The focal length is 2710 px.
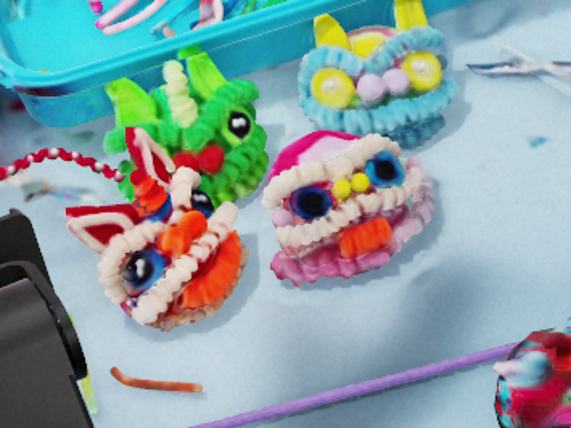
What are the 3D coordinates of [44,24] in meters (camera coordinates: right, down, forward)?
(-0.143, -0.112, 1.613)

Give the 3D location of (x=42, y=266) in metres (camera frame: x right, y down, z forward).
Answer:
(-0.110, 0.024, 1.225)

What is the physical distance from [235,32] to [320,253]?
0.141m

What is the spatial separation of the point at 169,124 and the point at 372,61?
0.398 ft

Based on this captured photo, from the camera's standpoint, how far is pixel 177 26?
1.605 m

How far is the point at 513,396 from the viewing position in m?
1.384

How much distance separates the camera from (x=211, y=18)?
1587 mm

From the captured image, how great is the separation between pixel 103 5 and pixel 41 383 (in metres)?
0.539

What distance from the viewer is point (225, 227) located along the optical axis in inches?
57.55

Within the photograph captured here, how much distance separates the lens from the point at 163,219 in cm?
144.7

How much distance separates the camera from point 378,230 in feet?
4.800

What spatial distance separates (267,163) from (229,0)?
0.127m

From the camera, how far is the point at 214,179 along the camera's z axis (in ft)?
4.914

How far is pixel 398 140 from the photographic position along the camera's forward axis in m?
1.528

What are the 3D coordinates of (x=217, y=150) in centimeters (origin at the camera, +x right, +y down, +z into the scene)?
(-3.7, -3.5, 149.4)

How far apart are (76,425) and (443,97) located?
1.545 feet

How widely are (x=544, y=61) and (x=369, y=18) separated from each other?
10.4cm

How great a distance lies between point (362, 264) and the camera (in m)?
1.469
